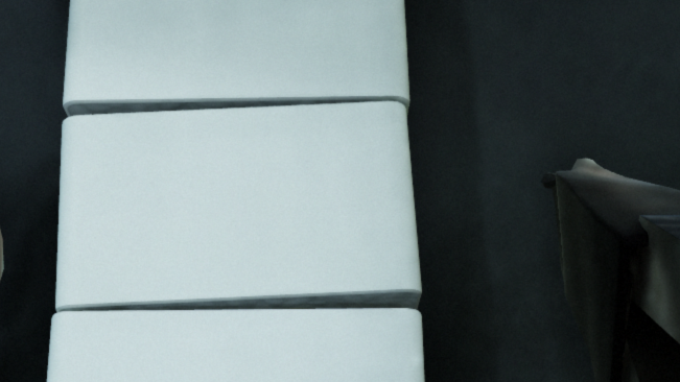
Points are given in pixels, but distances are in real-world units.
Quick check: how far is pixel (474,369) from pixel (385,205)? 4.1 centimetres
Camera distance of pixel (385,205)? 12.4 centimetres
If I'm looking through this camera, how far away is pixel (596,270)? 12.4 centimetres
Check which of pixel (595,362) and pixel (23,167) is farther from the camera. pixel (23,167)
